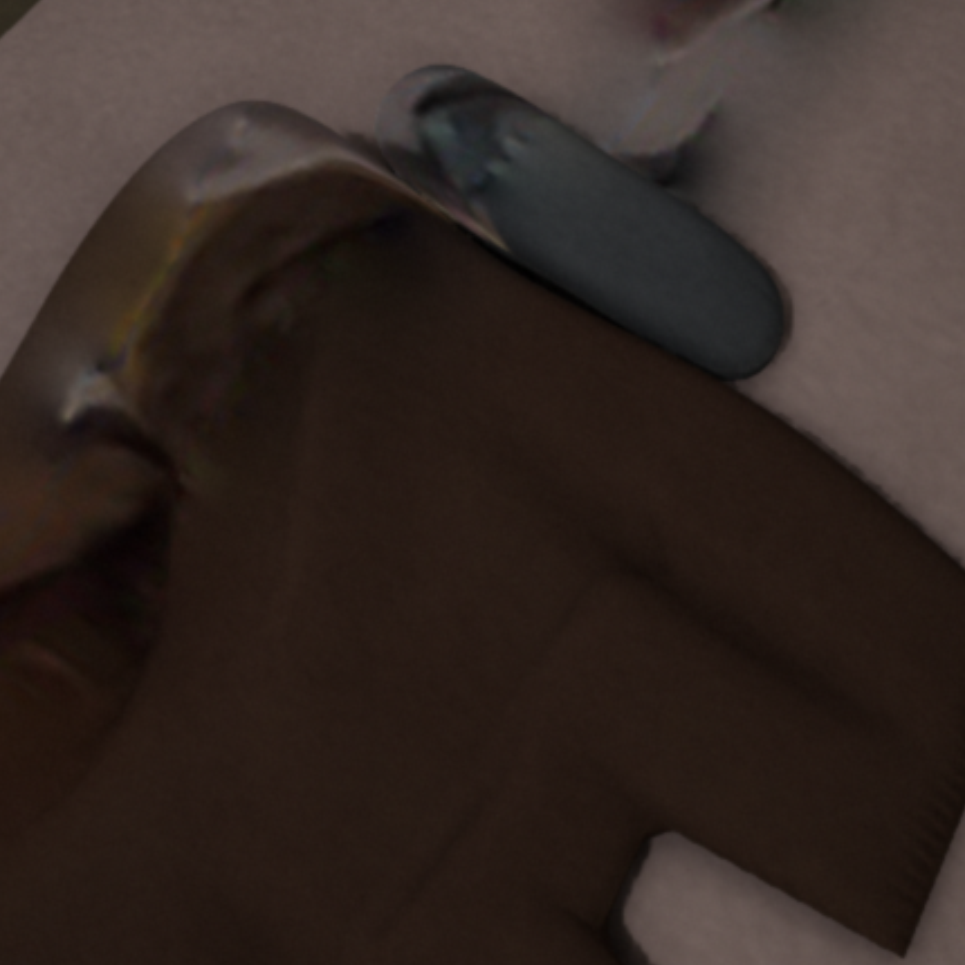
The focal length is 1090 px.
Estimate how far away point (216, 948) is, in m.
0.321
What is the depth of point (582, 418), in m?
0.360
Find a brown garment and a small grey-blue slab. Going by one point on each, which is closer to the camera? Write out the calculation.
Brown garment: at (265, 672), depth ≈ 33.6 cm
Small grey-blue slab: at (559, 214), depth ≈ 38.0 cm
Comparison: 33.6 < 38.0
Closer to the camera: brown garment
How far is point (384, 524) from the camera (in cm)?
34.6
